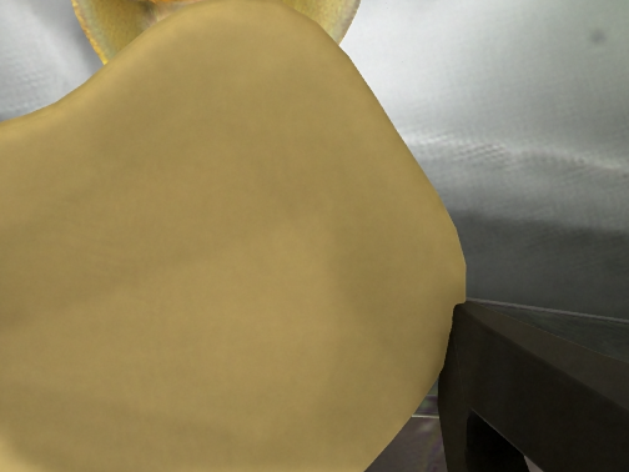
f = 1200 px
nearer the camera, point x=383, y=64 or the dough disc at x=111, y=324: the dough disc at x=111, y=324
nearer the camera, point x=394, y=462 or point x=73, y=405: point x=73, y=405
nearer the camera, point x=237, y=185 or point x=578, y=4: point x=237, y=185
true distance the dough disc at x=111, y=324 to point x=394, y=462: 6.5 inches
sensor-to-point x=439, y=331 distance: 5.5 inches
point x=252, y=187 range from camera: 5.1 inches
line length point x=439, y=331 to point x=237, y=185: 1.2 inches
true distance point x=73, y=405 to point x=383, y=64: 4.9 inches
